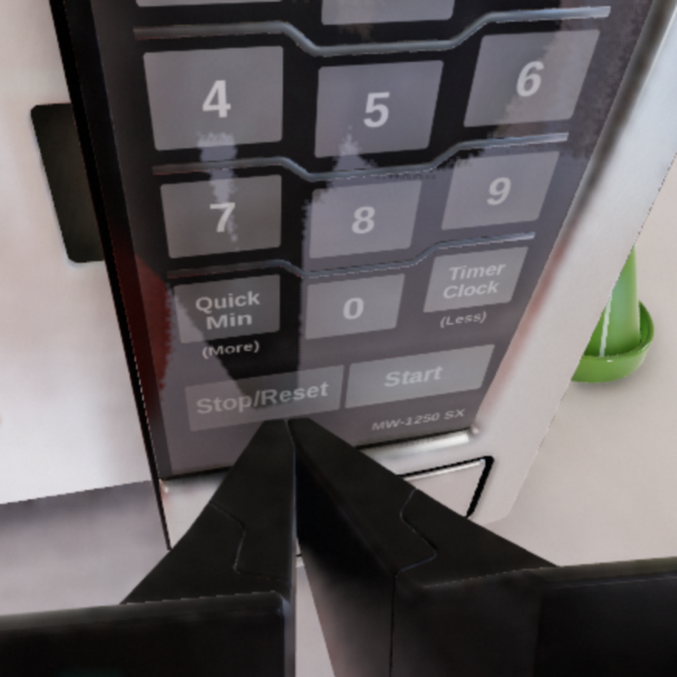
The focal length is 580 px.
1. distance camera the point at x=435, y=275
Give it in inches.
The depth is 3.9 inches.
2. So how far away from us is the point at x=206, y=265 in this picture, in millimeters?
That's 84 millimeters.
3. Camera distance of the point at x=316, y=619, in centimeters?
Close to 17.0 centimeters.
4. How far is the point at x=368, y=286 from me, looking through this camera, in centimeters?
Maybe 9.5 centimeters.
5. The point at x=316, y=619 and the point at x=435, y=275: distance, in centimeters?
11.6 centimeters
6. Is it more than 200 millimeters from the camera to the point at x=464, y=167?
no
